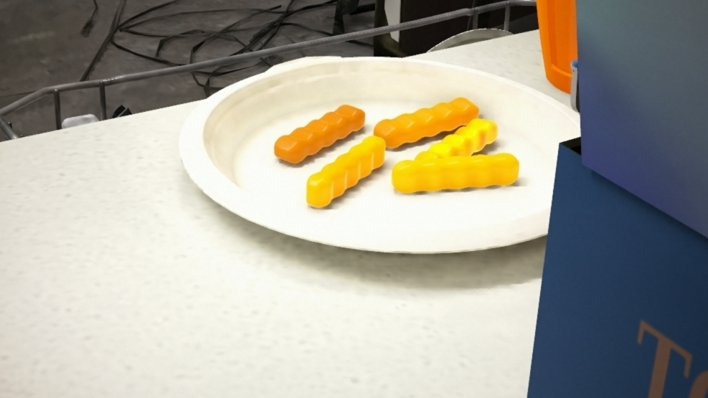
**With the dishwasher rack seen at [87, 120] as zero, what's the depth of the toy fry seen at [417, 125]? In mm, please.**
-409 mm.

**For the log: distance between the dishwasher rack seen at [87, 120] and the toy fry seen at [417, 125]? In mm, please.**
465 mm.

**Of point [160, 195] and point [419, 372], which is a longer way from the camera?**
Point [160, 195].

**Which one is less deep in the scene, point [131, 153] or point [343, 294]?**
Point [343, 294].

